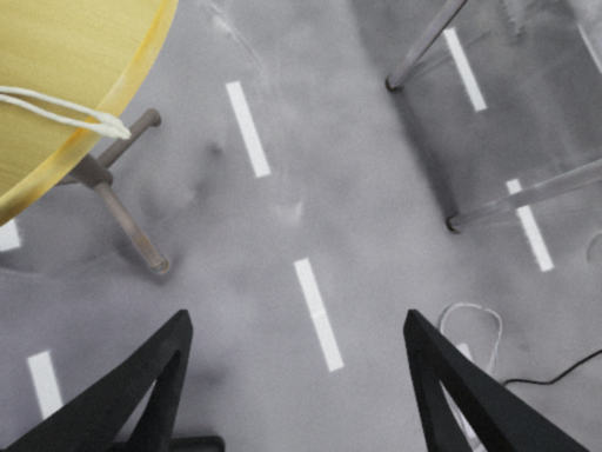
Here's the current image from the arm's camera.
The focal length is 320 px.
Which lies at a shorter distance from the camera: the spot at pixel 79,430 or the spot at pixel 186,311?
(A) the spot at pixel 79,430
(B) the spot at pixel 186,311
A
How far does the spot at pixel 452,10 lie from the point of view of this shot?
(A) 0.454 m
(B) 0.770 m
B
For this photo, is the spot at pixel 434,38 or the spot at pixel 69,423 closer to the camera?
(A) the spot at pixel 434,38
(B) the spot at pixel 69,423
B
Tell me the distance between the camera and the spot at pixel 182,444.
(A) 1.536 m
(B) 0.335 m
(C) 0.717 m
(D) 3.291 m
C
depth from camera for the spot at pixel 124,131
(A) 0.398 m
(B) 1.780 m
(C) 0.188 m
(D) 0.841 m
C
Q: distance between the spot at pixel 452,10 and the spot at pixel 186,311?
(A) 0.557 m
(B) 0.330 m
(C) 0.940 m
C
